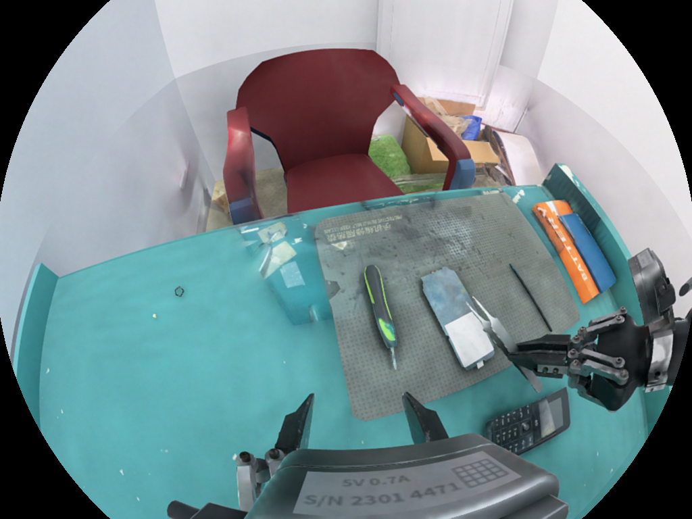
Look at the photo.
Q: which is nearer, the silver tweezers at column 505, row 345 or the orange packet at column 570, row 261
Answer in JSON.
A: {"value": "silver tweezers"}
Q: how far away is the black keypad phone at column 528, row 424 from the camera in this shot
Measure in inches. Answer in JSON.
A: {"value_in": 6.3}
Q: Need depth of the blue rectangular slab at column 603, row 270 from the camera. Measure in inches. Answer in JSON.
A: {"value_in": 9.6}
